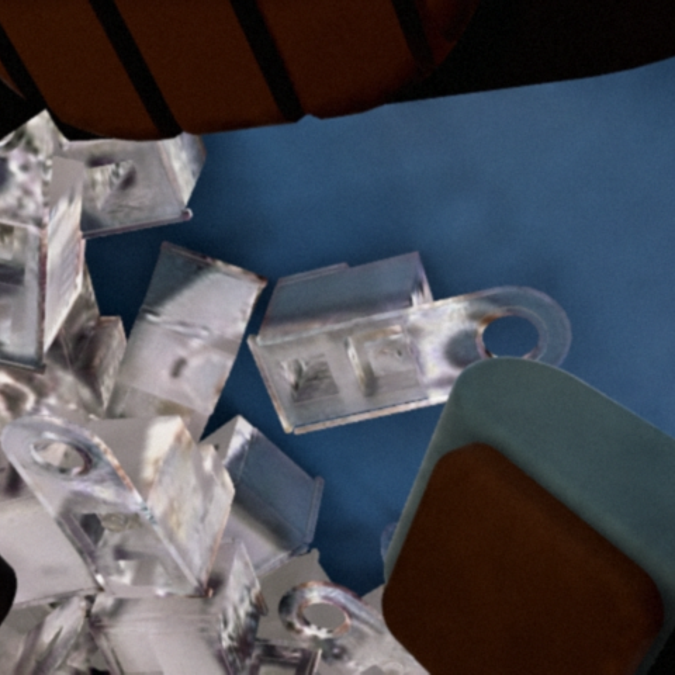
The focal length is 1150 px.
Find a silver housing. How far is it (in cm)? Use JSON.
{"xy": [189, 293], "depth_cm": 18.1}
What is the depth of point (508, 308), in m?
0.163
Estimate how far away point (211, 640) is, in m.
0.185
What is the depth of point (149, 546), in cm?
17.7
